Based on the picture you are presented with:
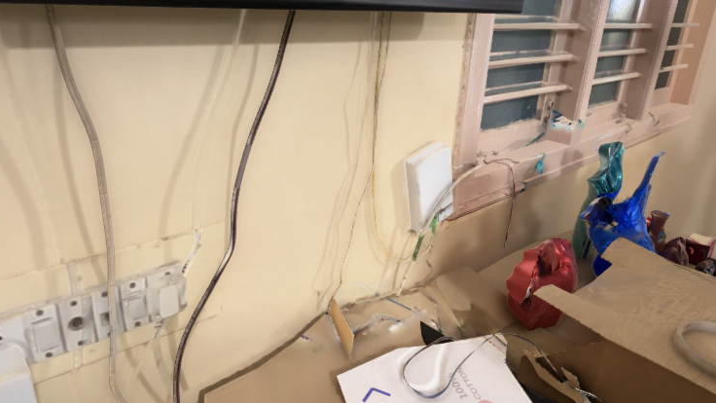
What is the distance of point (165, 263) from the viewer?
0.50m

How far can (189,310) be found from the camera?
21.25 inches

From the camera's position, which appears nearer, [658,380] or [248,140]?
[248,140]

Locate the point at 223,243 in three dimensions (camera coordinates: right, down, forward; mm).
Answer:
(-146, 46, 543)

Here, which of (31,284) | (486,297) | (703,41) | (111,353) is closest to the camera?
(31,284)

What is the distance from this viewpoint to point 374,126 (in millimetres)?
635

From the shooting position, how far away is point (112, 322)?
449mm

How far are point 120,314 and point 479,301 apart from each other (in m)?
0.55

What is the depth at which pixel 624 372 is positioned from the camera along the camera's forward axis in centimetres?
55.2

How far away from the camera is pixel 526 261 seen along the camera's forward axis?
0.80 meters

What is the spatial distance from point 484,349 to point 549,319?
7.44 inches

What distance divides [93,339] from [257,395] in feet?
0.63

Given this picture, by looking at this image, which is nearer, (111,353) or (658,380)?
(111,353)

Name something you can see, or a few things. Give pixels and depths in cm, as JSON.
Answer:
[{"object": "white wall box", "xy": [437, 171], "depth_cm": 73.4}, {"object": "dark hanging cable", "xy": [267, 99], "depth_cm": 47.7}]

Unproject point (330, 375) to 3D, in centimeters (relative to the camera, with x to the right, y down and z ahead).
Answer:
(-3.3, 20.9, 60.2)

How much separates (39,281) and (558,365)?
56.7 centimetres

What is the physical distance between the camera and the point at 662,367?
0.52m

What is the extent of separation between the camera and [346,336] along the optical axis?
628 mm
